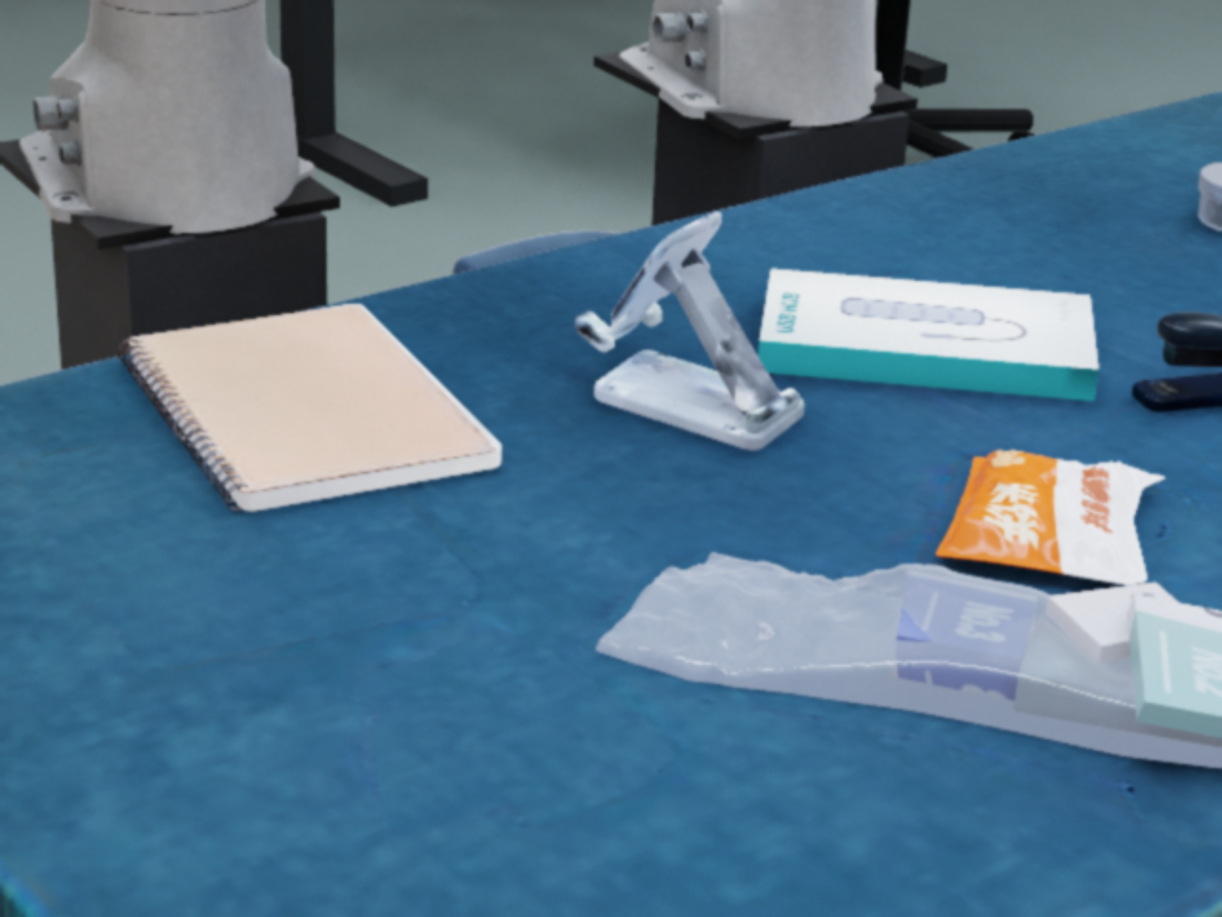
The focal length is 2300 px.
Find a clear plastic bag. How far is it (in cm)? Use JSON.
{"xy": [850, 644], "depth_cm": 102.6}
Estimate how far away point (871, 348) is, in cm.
131.5
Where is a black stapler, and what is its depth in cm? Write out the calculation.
Position in the image: (1184, 341)
Endpoints: (1189, 311), (1189, 366)
Size in the image = 366 - 311 = 55 px
Physical size ≈ 3.1 cm
Depth = focal length * physical size / size in the image = 2300 * 3.1 / 55 = 129.6 cm
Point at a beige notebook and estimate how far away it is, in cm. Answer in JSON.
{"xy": [302, 442], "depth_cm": 119.4}
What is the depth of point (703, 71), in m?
1.76
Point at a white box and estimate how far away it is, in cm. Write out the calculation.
Position in the image: (1011, 335)
Endpoints: (762, 320), (1095, 348)
Size in the image = sqrt((1095 - 762)^2 + (348 - 320)^2) = 334 px
Physical size ≈ 19.3 cm
Depth = focal length * physical size / size in the image = 2300 * 19.3 / 334 = 132.9 cm
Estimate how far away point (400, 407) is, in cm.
123.6
